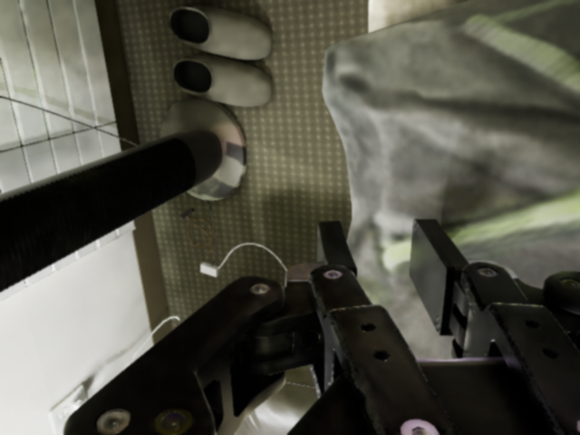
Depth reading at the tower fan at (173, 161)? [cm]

around 115.8 cm

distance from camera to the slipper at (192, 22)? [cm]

around 130.6 cm

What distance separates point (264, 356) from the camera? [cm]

around 12.1 cm

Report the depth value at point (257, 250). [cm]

around 148.9 cm

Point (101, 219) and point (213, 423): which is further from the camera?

point (101, 219)

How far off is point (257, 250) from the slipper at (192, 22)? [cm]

around 64.7 cm

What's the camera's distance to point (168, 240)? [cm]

around 161.1 cm

